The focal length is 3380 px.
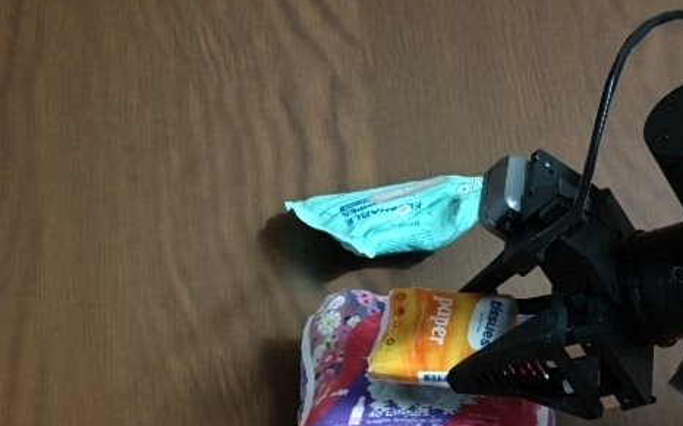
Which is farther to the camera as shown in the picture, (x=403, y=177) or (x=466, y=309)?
(x=403, y=177)

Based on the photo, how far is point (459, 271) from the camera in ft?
6.290

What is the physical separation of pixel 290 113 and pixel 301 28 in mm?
75

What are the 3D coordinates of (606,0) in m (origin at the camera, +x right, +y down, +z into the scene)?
(0.163, -0.131, 2.081)

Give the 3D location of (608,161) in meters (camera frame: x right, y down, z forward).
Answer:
(0.157, -0.030, 1.981)

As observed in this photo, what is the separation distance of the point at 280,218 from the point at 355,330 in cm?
14.6

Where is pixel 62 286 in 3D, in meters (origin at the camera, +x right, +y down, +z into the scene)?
(-0.157, 0.041, 1.904)

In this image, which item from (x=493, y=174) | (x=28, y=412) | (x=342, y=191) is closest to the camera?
(x=493, y=174)

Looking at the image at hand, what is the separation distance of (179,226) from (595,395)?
0.320m

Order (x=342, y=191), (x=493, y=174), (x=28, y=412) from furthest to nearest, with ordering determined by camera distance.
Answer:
1. (x=342, y=191)
2. (x=28, y=412)
3. (x=493, y=174)

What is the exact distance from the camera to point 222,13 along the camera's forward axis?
206.7 cm

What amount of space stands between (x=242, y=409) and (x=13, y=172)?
0.746 ft

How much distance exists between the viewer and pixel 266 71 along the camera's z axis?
203.1cm

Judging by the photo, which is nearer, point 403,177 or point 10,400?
point 10,400

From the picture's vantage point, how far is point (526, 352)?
1698 millimetres

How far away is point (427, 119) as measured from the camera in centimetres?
200.4

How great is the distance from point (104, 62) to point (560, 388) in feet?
1.428

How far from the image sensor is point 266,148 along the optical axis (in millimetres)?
1985

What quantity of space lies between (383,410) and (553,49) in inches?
14.13

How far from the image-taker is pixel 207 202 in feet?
6.406

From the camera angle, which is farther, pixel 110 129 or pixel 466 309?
pixel 110 129

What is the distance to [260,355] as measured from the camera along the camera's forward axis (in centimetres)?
187.0

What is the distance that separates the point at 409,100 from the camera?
2015mm
